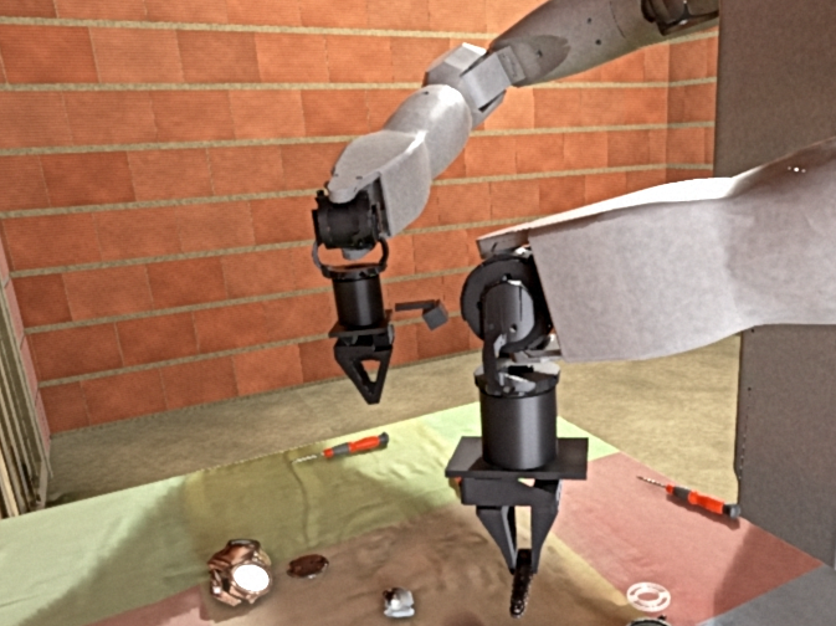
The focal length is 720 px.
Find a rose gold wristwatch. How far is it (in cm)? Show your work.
Pixel: (246, 574)
Edges: (210, 574), (270, 569)
Size in pixels = sqrt((270 - 210)^2 + (574 - 569)^2) = 60 px
Real size: about 5.2 cm
Distance = focal length * real size / size in pixels = 720 * 5.2 / 60 = 62.4 cm
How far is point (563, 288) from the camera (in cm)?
44.2
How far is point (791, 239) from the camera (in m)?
0.362
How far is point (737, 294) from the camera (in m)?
0.391
